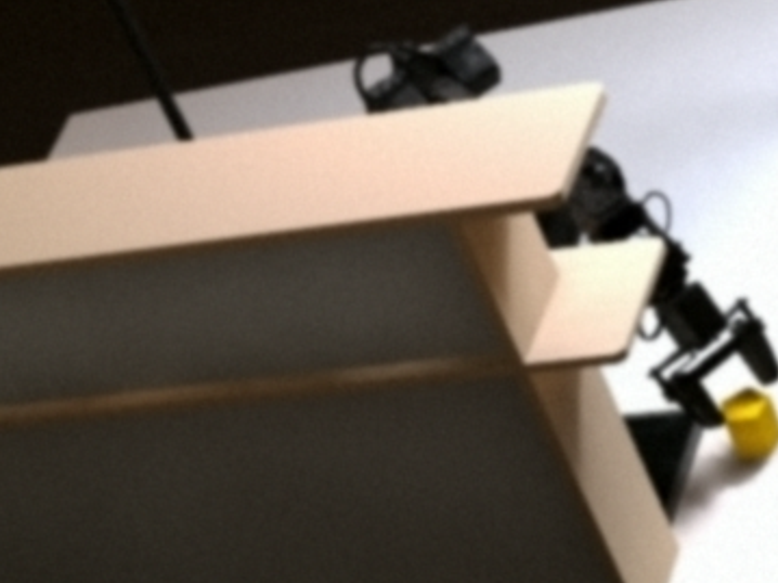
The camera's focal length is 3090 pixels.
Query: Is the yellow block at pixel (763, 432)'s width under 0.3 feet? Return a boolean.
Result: true
